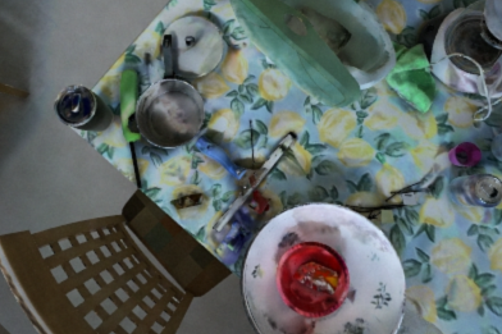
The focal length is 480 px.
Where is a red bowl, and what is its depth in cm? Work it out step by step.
Location: (290, 286)
Edges: (313, 241), (313, 317)
Apparent size = 317 − 241 = 76 px
True size ≈ 14.8 cm
Depth = focal length × true size ÷ apparent size = 480 × 14.8 ÷ 76 = 93.5 cm
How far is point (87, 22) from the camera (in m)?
2.030
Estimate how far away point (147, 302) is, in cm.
179.5
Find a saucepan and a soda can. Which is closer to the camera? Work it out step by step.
Saucepan: at (173, 106), depth ≈ 113.8 cm
Soda can: at (460, 186), depth ≈ 97.6 cm
Compare the depths: 97.6 < 113.8
Closer: soda can
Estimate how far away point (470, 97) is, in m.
1.073
